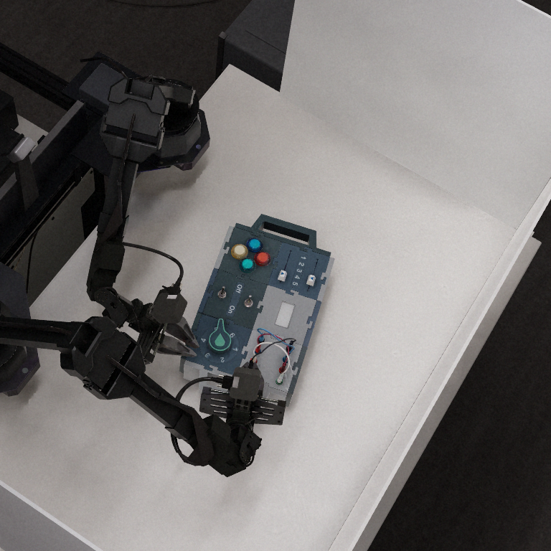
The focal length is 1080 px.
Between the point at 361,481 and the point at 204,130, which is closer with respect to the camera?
the point at 361,481

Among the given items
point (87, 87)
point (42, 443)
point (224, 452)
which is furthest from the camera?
point (87, 87)

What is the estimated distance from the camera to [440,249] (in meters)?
2.27

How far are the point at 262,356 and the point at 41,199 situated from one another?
1.751 feet

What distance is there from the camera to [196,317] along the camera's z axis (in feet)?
6.72

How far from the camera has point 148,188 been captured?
2261 millimetres

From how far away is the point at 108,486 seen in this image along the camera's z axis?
6.500ft

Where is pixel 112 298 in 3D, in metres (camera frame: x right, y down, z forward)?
(-0.281, 0.040, 1.855)

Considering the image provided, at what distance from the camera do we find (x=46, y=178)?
212.2 cm

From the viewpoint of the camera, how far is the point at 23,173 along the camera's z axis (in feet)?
6.50

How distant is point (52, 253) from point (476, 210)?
0.94m

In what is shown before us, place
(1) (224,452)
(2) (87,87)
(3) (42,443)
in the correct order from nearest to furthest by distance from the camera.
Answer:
(1) (224,452), (3) (42,443), (2) (87,87)

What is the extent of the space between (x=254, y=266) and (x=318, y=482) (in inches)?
17.02

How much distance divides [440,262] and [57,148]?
2.677ft

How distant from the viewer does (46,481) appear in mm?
1974

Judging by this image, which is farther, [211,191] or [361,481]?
[211,191]

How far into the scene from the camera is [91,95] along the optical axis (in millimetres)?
2171

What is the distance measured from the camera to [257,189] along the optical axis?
2.29m

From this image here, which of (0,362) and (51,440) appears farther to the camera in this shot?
(51,440)

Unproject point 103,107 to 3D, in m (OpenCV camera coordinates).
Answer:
(-0.348, -0.340, 2.181)

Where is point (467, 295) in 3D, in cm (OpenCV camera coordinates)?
(39.7, 4.1, 222.5)

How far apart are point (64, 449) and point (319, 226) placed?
0.70 meters

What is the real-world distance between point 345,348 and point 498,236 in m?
0.43
